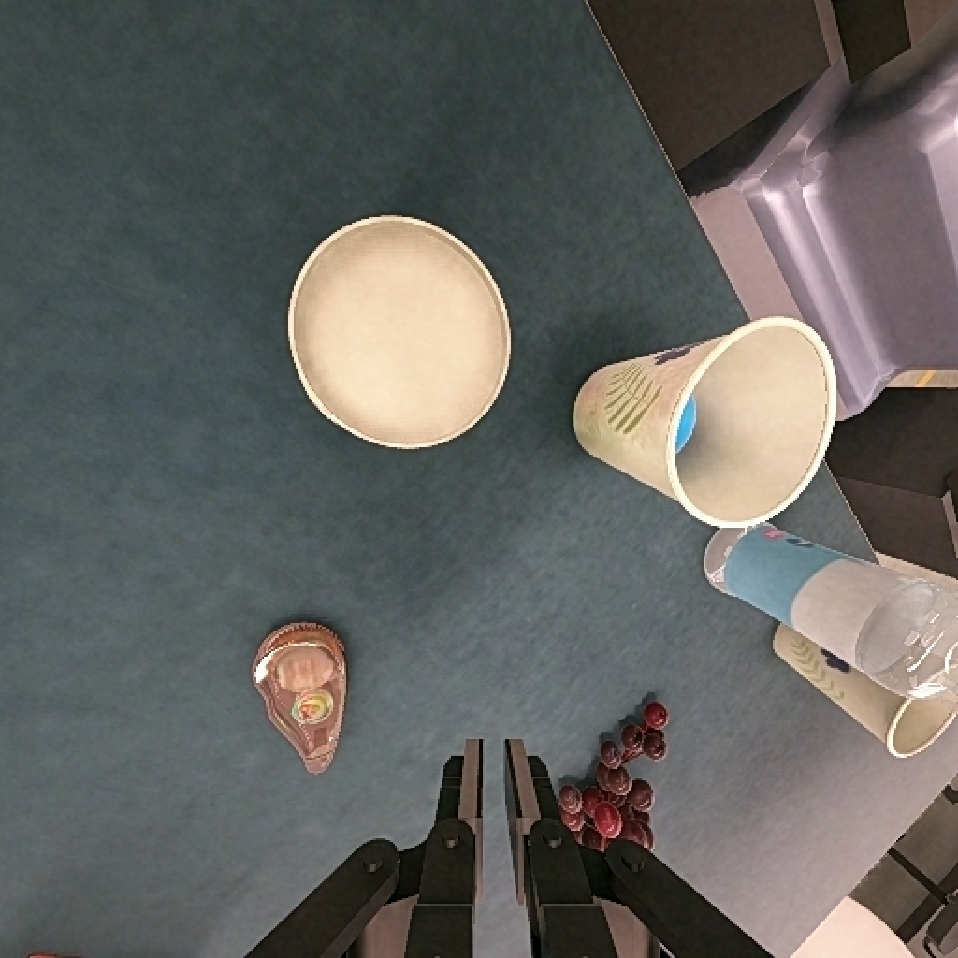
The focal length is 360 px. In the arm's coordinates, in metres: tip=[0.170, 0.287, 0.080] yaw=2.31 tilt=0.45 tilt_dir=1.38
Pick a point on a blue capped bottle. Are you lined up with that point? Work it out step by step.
Blue capped bottle: at (882, 609)
Where the gripper would land: (447, 624)
Gap right in the picture ≈ 0.190 m
Gap up in the picture ≈ 0.034 m
Picture right, in the arm's axes = (cos(yaw), sin(yaw)) = (cos(2.31), sin(2.31)) = (-0.674, 0.739)
Picture up, in the arm's axes = (-sin(yaw), cos(yaw)) = (-0.739, -0.674)
Move = gap right × picture right + gap up × picture up = 0.190 × (-0.674, 0.739) + 0.034 × (-0.739, -0.674) = (-0.153, 0.117) m
New position = tip + move = (0.170, 0.287) + (-0.153, 0.117) = (0.017, 0.404) m
Distance to move = √((-0.153)² + 0.117²) = 0.193 m
Lined up (within 0.02 m)? 0.193 ≥ 0.02, so no
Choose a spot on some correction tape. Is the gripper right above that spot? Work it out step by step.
Correction tape: at (296, 655)
Where the gripper would land: (447, 624)
Gap right in the picture ≈ -0.077 m
Gap up in the picture ≈ 0.011 m, after correcting for the viewing angle (in raw pixels, the point is below the landing spot)
Picture right, in the arm's axes = (cos(yaw), sin(yaw)) = (cos(2.31), sin(2.31)) = (-0.674, 0.739)
Picture up, in the arm's axes = (-sin(yaw), cos(yaw)) = (-0.739, -0.674)
Move = gap right × picture right + gap up × picture up = -0.077 × (-0.674, 0.739) + 0.011 × (-0.739, -0.674) = (0.044, -0.064) m
New position = tip + move = (0.170, 0.287) + (0.044, -0.064) = (0.214, 0.223) m
Distance to move = √(0.044² + (-0.064)²) = 0.078 m
Lined up (within 0.02 m)? 0.078 ≥ 0.02, so no
